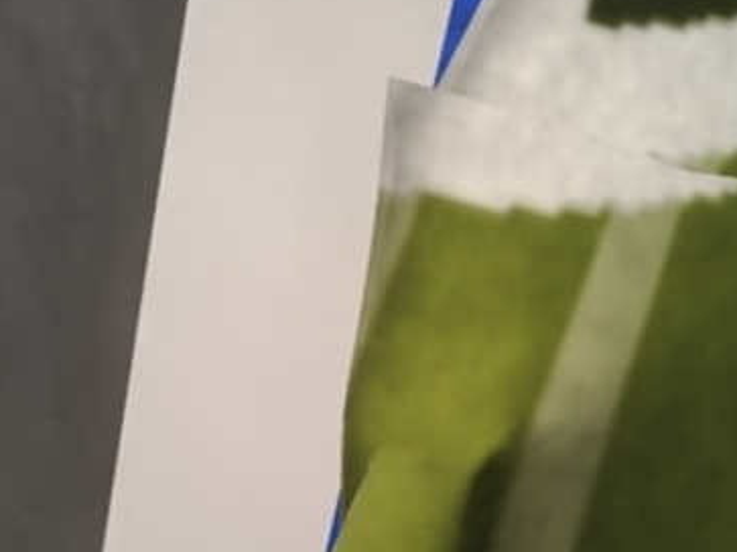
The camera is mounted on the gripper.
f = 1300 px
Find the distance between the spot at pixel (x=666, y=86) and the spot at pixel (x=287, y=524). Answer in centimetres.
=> The distance is about 23.5 cm.
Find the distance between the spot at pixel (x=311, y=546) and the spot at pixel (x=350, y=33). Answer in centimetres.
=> The distance is about 13.7 cm.
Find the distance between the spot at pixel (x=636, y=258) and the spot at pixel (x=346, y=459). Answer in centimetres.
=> The distance is about 3.5 cm.
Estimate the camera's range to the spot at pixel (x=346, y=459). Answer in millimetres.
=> Somewhere near 121 mm.
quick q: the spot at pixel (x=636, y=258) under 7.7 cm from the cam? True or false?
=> False
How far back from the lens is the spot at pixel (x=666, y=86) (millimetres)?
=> 136 mm.
